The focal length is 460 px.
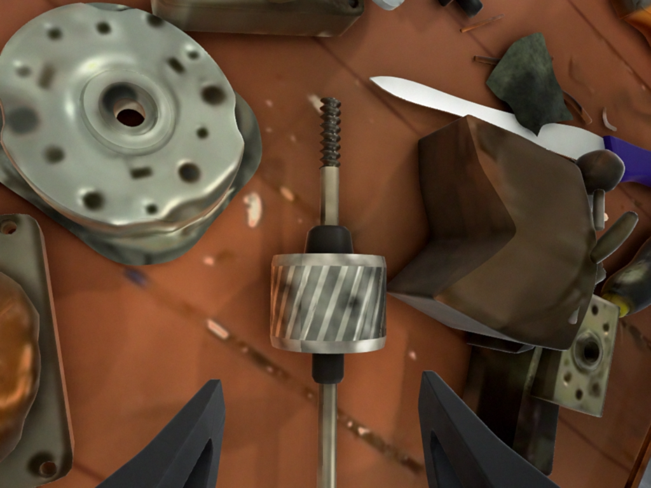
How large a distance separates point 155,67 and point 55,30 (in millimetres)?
29

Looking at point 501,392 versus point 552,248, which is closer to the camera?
point 552,248

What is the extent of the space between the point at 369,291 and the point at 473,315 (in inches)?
1.52

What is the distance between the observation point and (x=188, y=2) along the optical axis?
0.15 m

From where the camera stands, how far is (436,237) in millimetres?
203

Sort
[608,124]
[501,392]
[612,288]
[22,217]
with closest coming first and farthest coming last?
[22,217] < [501,392] < [612,288] < [608,124]

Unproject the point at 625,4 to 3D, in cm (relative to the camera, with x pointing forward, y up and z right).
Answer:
(25.2, 13.2, 16.5)

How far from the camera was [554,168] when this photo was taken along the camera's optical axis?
171 millimetres

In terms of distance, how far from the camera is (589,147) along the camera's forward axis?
0.24m

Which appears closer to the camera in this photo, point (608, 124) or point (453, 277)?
point (453, 277)

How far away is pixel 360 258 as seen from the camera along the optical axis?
15.1 centimetres

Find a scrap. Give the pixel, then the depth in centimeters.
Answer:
(575, 105), 24.1 centimeters

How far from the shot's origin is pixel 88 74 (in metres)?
0.14

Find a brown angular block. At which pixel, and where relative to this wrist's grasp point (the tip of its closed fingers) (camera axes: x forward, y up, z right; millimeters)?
(517, 290), offset (29, 25, 67)

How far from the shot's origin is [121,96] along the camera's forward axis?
0.14 metres

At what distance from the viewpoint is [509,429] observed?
0.594ft

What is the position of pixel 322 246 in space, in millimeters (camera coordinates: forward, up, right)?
(160, -1, -1)

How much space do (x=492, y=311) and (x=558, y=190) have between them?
0.05 m

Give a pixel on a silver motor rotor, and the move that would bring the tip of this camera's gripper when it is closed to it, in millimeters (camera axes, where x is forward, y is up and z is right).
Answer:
(308, 288), offset (21, 26, -4)

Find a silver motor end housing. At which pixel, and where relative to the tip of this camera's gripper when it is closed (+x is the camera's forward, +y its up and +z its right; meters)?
(107,70), offset (0.015, 0.094, -0.066)

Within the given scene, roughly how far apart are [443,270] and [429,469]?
77 millimetres
